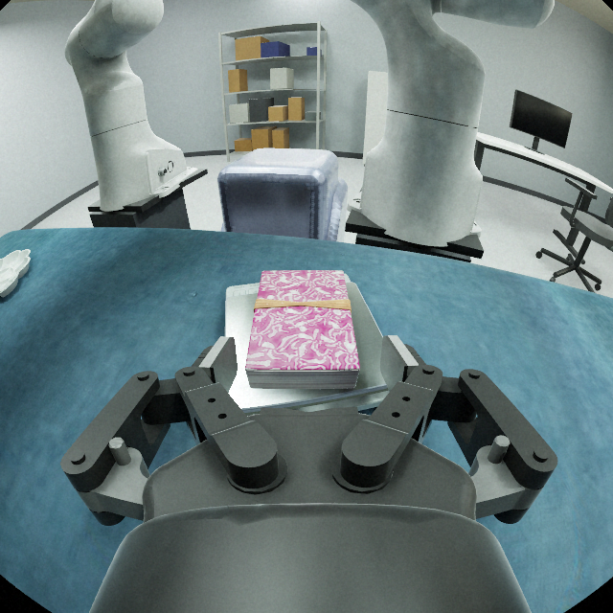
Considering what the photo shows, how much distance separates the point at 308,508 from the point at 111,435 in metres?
0.07

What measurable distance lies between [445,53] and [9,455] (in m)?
0.50

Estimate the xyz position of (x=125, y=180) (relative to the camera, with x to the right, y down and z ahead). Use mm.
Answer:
(-305, -213, 400)

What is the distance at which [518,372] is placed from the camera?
0.18m

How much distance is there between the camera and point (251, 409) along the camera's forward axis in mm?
148

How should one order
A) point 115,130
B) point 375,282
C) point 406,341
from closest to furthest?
point 406,341 < point 375,282 < point 115,130

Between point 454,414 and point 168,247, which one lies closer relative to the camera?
point 454,414

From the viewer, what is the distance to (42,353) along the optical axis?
18.8 cm

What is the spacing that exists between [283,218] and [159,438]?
0.46m

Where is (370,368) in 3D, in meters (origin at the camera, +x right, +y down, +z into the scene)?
(0.038, 0.036, 0.168)

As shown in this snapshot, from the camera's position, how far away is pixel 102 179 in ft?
1.28

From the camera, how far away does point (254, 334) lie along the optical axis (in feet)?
0.53

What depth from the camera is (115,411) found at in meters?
0.08

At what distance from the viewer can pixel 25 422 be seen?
137 millimetres

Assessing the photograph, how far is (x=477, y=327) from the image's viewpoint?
0.718 ft

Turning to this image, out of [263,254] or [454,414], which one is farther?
[263,254]

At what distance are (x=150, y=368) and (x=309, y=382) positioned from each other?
0.12m
